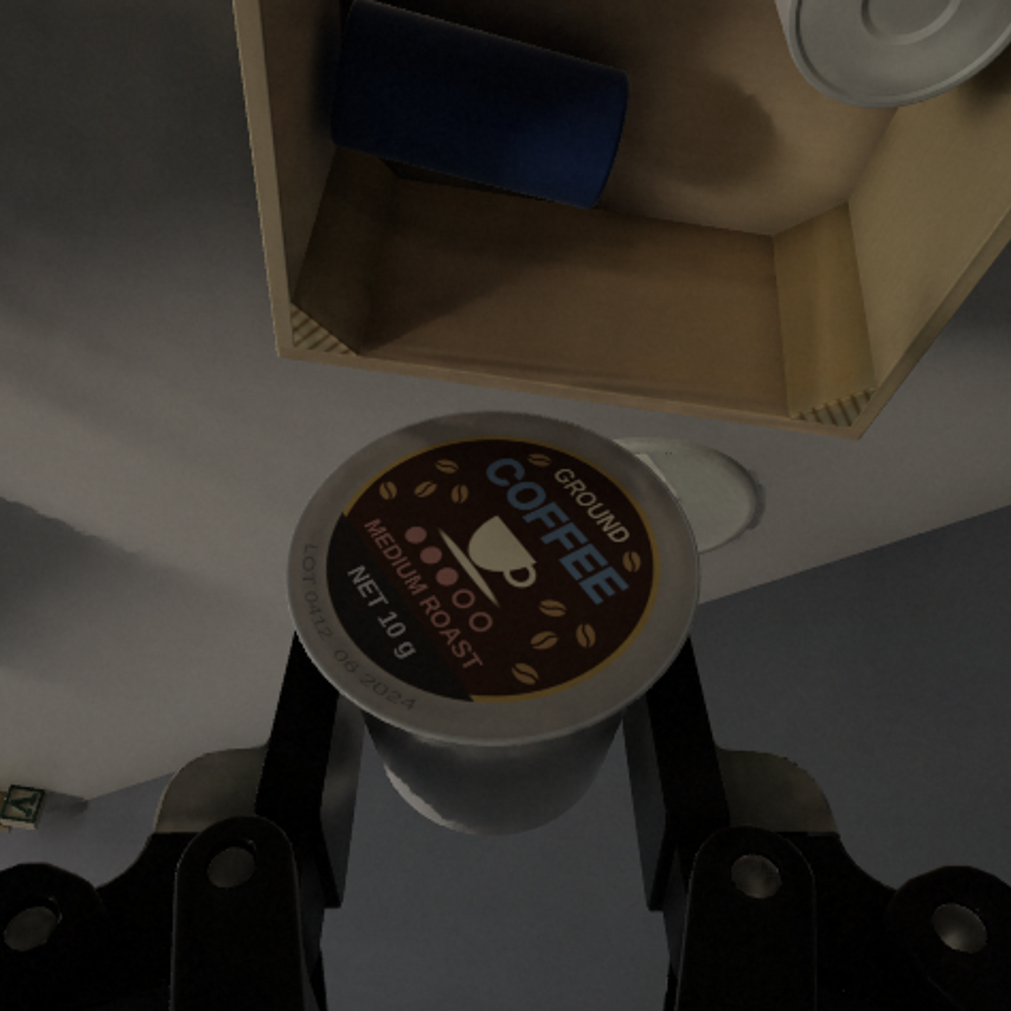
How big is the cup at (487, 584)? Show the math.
Physical size ≈ 5.1 cm
Edge pixels: (377, 751), (591, 430)
Apparent size = √((591 − 377)² + (751 − 430)²) = 386 px
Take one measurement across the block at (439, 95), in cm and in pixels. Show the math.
Physical size ≈ 5.7 cm
Edge pixels: (337, 69), (620, 141)
Apparent size = √((620 − 337)² + (141 − 69)²) = 292 px
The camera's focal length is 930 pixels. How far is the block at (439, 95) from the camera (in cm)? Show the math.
Distance = focal length × physical size ÷ apparent size = 930 × 5.7 ÷ 292 = 18.2 cm
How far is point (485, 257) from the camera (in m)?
0.221
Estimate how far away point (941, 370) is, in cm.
27.8
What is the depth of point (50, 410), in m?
0.336
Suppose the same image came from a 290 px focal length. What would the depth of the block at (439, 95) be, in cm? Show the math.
Distance = focal length × physical size ÷ apparent size = 290 × 5.7 ÷ 292 = 5.7 cm
